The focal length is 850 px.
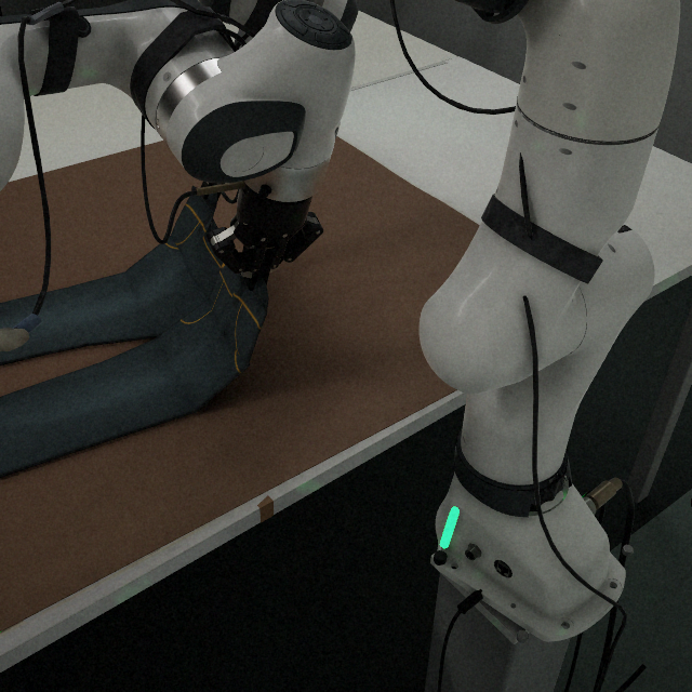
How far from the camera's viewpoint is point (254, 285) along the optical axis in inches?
38.57

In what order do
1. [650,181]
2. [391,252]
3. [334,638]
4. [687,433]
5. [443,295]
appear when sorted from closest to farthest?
[443,295] → [391,252] → [650,181] → [334,638] → [687,433]

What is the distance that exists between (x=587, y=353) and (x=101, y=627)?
3.932 ft

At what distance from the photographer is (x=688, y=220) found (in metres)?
1.384

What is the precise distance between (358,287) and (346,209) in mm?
215

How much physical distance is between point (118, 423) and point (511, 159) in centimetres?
55.6

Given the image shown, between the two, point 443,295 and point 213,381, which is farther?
point 213,381

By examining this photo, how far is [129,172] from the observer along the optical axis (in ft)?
4.744

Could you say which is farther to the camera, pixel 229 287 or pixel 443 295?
pixel 229 287

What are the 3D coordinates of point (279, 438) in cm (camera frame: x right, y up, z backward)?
(-7.7, -10.7, -97.9)

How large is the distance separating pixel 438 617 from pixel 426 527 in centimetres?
75.1

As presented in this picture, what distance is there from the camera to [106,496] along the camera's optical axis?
90.6cm

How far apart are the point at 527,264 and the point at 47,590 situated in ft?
1.787

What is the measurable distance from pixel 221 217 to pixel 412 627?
86.5 cm

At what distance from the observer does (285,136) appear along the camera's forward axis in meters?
0.717

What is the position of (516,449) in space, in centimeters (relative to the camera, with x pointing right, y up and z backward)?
(16.8, -10.2, -83.8)

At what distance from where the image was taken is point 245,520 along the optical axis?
899 millimetres

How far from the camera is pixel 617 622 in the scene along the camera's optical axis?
1.655 metres

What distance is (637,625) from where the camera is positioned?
1.650m

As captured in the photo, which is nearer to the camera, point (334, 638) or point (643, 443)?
point (334, 638)

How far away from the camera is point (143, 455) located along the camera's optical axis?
953 mm

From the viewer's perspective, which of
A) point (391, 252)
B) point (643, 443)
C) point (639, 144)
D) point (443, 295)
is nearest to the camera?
point (639, 144)

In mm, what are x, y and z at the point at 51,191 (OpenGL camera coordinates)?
(-482, 252, -1387)
